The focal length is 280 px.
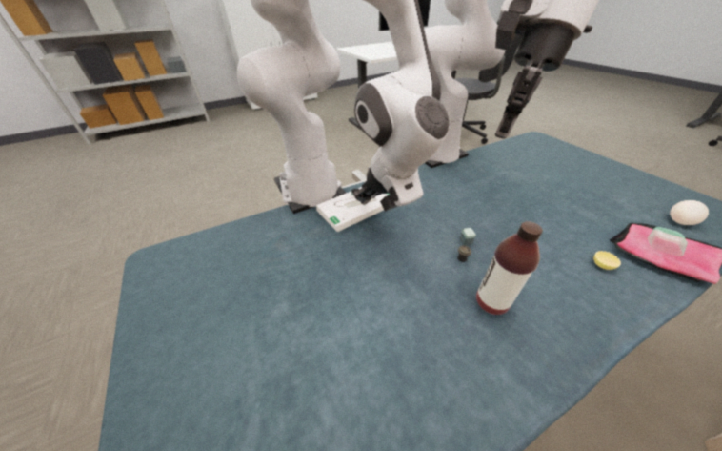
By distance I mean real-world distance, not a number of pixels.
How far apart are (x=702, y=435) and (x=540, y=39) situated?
1.492m

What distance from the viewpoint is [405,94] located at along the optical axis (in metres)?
0.454

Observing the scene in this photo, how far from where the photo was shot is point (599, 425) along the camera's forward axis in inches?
39.37

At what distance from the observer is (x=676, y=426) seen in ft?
3.254

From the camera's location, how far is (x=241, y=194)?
7.172 feet

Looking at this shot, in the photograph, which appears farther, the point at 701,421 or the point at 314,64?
the point at 701,421

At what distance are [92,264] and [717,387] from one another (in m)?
3.103

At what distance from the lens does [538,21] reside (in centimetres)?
43.3

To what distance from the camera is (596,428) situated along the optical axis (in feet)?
3.261

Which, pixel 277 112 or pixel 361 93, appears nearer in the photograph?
pixel 361 93

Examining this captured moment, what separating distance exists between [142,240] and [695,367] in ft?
9.656

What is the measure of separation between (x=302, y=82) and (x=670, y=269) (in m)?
0.877

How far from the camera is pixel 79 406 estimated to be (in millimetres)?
1092

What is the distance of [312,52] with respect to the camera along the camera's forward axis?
59.5 centimetres

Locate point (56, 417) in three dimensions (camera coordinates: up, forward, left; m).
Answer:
(-0.740, 1.067, 1.177)

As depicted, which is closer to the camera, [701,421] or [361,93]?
[361,93]

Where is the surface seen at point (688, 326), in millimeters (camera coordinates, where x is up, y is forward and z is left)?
(-469, 1272, -1519)
